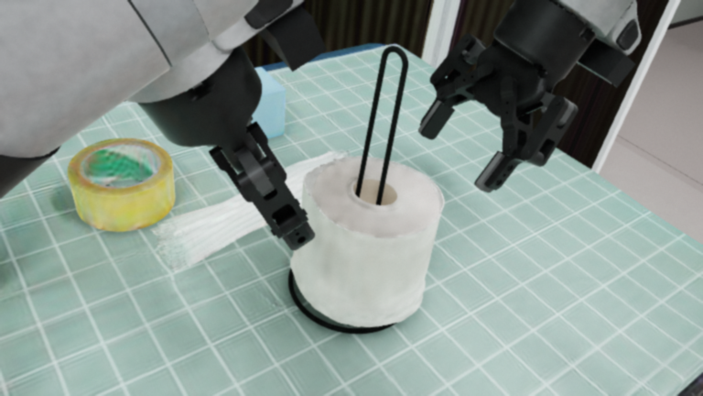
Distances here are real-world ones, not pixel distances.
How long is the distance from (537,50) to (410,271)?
0.708 ft

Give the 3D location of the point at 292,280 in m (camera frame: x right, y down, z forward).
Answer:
(-0.059, 0.082, 0.588)

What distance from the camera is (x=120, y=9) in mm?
202

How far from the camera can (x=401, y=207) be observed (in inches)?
20.68

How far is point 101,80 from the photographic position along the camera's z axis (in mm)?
214

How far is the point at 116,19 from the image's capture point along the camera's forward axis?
0.20 metres

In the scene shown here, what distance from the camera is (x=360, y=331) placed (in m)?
0.55

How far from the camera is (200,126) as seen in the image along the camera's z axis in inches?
14.34

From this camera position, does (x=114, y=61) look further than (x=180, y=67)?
No

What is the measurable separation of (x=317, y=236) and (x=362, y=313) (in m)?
0.08

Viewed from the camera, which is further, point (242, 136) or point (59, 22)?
point (242, 136)

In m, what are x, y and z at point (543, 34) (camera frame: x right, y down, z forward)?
(0.157, -0.134, 0.486)

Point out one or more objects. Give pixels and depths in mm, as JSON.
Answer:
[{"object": "yellow tape roll", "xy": [153, 202], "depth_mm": 618}, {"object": "black toilet paper holder", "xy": [391, 48], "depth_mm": 468}]

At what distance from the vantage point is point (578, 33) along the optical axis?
0.48m

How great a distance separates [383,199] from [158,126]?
0.808 ft

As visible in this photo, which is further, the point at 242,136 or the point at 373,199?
the point at 373,199

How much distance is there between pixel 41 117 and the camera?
20.9 cm

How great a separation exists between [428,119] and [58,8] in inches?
16.75
